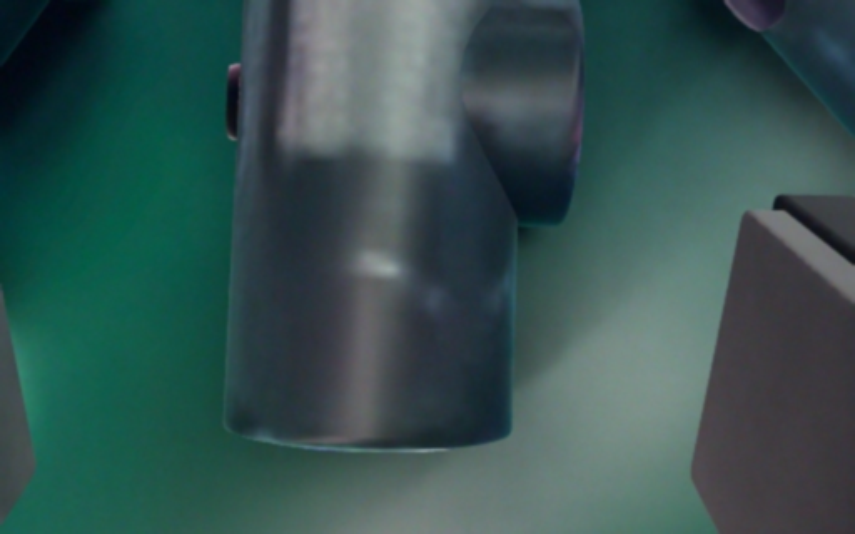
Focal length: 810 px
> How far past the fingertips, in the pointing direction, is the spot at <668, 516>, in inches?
2.2
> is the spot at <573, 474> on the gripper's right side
Yes.
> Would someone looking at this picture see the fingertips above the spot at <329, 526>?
Yes.
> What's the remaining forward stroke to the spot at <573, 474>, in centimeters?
6.2
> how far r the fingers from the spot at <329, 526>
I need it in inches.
4.0
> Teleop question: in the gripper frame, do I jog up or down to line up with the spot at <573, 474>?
down
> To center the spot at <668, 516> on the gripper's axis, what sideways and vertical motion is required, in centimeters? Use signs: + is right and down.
[5.1, 6.9]
